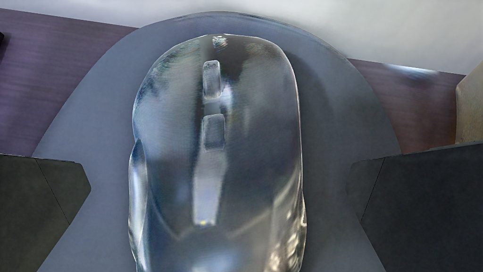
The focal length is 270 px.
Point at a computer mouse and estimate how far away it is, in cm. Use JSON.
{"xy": [220, 140], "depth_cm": 8.7}
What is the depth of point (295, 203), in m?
0.09
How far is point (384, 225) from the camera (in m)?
0.07
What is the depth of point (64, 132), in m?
0.13
